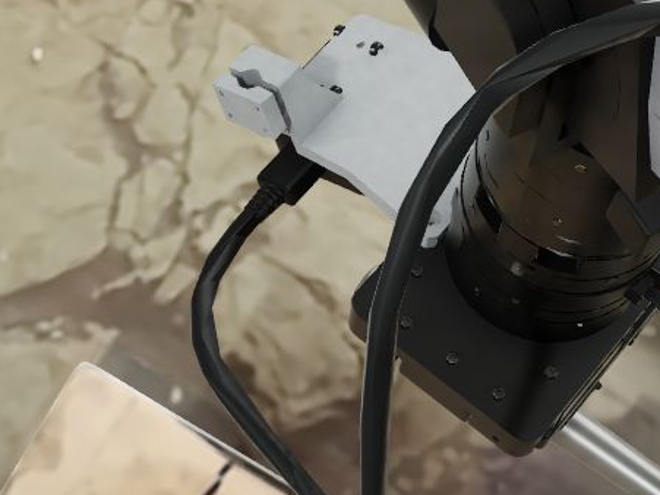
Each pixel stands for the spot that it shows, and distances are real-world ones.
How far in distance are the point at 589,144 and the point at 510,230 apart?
0.084 metres

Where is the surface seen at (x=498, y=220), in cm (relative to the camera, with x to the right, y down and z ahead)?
(4.3, -0.7, 48.0)

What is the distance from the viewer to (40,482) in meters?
0.595

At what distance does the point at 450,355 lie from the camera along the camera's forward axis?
50.9 cm

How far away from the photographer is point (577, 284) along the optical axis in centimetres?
48.1

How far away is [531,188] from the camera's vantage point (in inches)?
17.59

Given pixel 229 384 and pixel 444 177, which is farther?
pixel 229 384

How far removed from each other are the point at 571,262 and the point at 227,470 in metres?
0.172

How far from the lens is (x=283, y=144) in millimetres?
566

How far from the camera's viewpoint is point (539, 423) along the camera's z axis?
0.505 m

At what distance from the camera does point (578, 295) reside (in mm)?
486

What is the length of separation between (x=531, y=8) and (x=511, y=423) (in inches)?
6.73

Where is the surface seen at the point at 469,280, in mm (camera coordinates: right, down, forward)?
(38, 9, 509)

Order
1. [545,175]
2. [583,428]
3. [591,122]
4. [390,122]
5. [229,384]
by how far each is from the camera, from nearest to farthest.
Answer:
[591,122], [545,175], [229,384], [390,122], [583,428]

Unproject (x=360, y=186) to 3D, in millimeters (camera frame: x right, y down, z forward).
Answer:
(9, -17, 525)

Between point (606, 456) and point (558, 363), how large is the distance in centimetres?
8.9

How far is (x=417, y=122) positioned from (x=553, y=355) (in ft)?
0.254

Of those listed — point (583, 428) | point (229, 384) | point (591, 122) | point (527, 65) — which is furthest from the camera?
point (583, 428)

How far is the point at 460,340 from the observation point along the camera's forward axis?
51.3cm

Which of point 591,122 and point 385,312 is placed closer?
point 385,312

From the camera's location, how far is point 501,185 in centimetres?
46.0

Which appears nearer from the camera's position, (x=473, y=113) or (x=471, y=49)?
(x=473, y=113)
